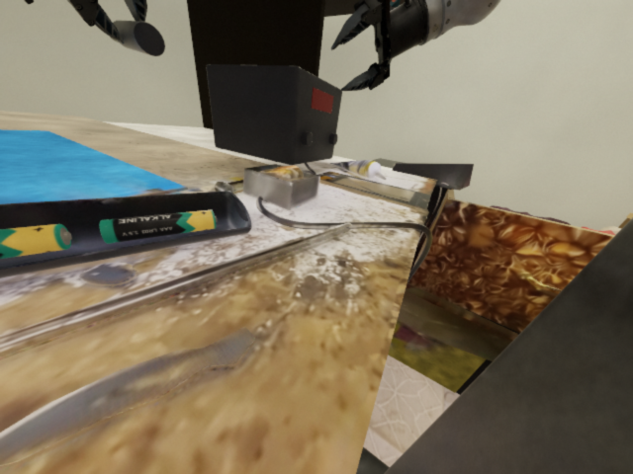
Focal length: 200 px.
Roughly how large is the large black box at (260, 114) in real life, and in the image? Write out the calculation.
True span ≈ 24.3 cm
Opposite edges: (211, 113), (339, 116)
Span in the image = sqrt((339 - 211)^2 + (116 - 113)^2) = 128 px
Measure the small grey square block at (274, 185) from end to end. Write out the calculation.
True span ≈ 6.3 cm
Opposite edges: (243, 182), (318, 190)
Span in the image = sqrt((318 - 243)^2 + (190 - 182)^2) = 75 px
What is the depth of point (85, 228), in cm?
9.0
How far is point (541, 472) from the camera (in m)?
0.099
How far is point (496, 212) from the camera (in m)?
0.425
